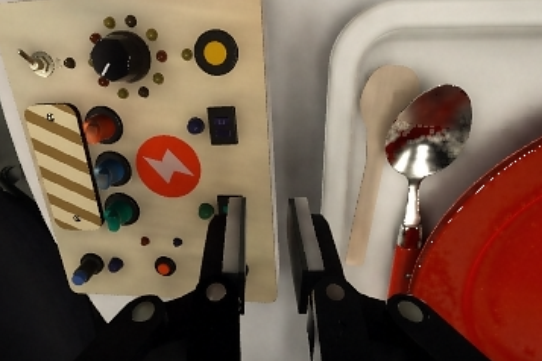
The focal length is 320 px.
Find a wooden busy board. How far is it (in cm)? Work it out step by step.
Pixel: (148, 149)
Edges: (33, 162), (273, 139)
Size in the image = sqrt((273 - 33)**2 + (162 - 139)**2) = 241 px
True size ~ 14.6 cm
Depth = focal length * true size / size in the image = 320 * 14.6 / 241 = 19.4 cm
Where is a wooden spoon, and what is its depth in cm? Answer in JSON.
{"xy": [378, 119], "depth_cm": 18.7}
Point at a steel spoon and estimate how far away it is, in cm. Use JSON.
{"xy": [448, 108], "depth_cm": 16.6}
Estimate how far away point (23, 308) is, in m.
0.67
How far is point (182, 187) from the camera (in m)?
0.19
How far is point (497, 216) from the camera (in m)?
0.18
